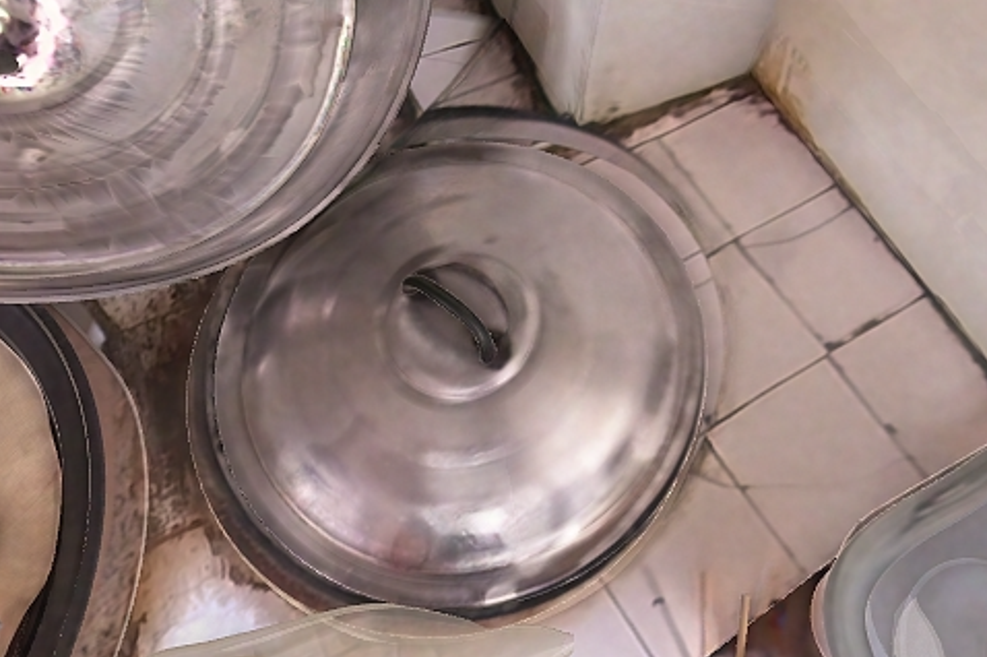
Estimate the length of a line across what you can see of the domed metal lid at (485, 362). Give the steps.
Actual span: about 45.4 cm
Opposite edges: (274, 537), (656, 221)
Span in pixels = sqrt((656 - 274)^2 + (537 - 221)^2) = 496 px
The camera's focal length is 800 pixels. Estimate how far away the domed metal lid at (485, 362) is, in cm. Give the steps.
Distance = focal length * actual span / span in pixels = 800 * 45.4 / 496 = 73.2 cm
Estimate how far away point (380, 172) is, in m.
0.841
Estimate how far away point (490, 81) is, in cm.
93.1
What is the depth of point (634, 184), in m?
0.875
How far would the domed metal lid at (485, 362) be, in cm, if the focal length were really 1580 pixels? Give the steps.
Distance = focal length * actual span / span in pixels = 1580 * 45.4 / 496 = 144.6 cm
